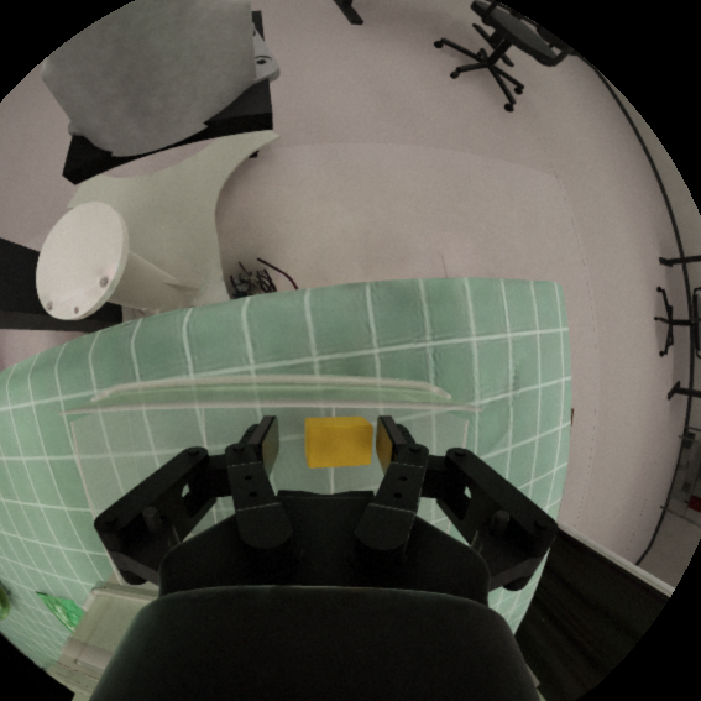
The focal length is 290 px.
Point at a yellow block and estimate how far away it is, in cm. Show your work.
Pixel: (334, 437)
Opposite edges: (305, 442), (371, 442)
Size in the image = 371 - 305 = 66 px
Real size ≈ 3.6 cm
Distance from the camera = focal length * real size / size in the image = 290 * 3.6 / 66 = 15.8 cm
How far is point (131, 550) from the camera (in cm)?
6.1
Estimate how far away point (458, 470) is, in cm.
9.4
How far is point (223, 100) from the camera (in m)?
0.13
